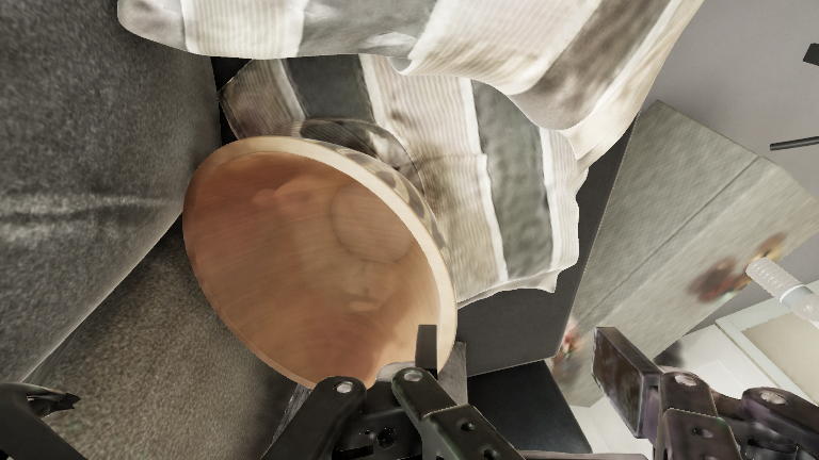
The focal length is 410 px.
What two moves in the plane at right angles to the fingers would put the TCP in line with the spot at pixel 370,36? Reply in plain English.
Centering the claw on the spot at pixel 370,36 means moving it 71 mm left and 144 mm up.

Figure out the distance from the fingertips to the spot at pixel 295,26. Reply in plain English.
From the end effector fingertips to the spot at pixel 295,26 it is 210 mm.

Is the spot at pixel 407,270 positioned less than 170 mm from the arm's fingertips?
No.

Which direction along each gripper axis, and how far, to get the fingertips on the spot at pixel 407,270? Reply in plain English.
The TCP reaches the spot at pixel 407,270 after a tool-frame translation of 62 mm left, 73 mm down and 349 mm forward.

